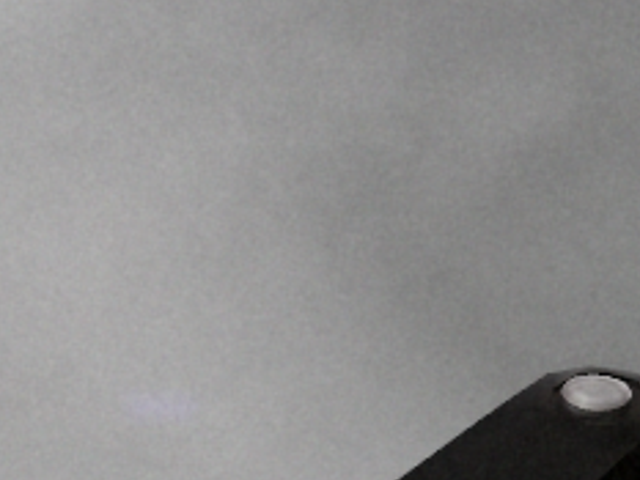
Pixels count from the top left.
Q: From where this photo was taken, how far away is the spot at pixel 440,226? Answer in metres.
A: In camera coordinates, the spot at pixel 440,226 has a depth of 0.225m.
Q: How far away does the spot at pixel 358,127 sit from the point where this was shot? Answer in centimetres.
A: Relative to the camera, the spot at pixel 358,127 sits at a depth of 21.7cm.
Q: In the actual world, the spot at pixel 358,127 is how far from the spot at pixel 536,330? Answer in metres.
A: The estimated distance from the spot at pixel 536,330 to the spot at pixel 358,127 is 0.044m.
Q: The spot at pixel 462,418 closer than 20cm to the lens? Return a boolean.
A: False
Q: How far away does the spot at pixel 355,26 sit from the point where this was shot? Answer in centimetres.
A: In camera coordinates, the spot at pixel 355,26 has a depth of 20.9cm.
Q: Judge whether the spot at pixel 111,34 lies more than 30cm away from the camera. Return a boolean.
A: False
